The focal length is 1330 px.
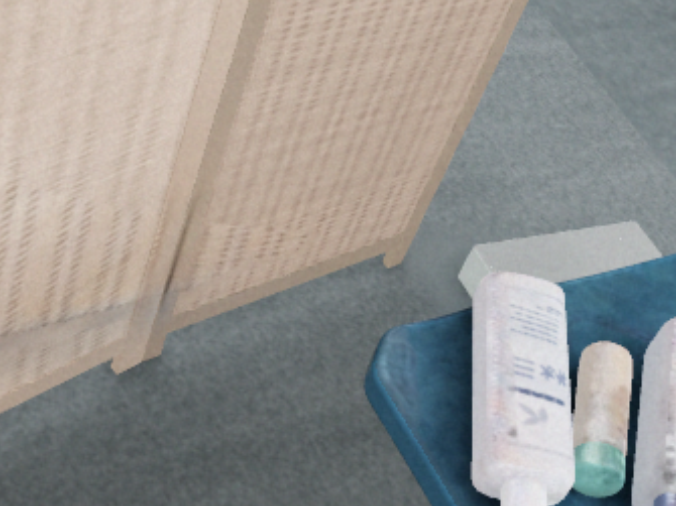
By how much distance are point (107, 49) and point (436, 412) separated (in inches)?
21.23

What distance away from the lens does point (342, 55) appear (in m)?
1.54

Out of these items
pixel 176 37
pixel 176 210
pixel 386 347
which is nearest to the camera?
pixel 386 347

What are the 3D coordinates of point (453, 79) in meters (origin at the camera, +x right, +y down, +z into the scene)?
(0.150, -0.227, 1.737)

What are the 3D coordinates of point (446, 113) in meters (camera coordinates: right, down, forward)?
(0.147, -0.188, 1.797)

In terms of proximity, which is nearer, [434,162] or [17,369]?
[17,369]

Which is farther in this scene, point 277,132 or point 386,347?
point 277,132

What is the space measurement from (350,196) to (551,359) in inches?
35.64

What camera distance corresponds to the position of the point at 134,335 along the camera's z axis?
1734 mm

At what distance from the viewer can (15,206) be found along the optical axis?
1.35 meters

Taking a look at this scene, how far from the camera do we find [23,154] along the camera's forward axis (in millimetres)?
1299

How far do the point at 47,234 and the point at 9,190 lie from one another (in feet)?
0.37

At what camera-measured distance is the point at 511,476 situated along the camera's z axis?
34.02 inches

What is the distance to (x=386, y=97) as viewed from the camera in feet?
5.49

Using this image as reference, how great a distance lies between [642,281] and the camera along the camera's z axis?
3.532ft

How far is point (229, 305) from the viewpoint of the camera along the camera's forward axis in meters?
1.83

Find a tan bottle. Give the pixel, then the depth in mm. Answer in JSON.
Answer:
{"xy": [594, 377], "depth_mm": 943}

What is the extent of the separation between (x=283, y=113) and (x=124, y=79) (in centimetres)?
28.1
